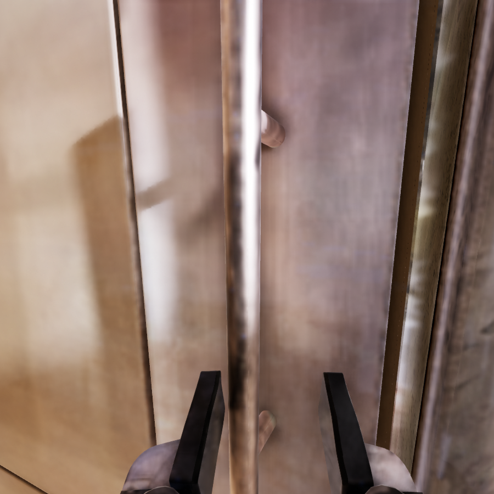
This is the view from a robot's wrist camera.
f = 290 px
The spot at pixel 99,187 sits 5.4 in from the gripper's fingertips.
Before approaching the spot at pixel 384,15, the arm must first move 1.4 in to the right and 4.6 in up.
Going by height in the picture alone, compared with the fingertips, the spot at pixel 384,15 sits higher.
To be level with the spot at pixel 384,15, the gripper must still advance 1.7 in.
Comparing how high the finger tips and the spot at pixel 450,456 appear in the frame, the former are higher.
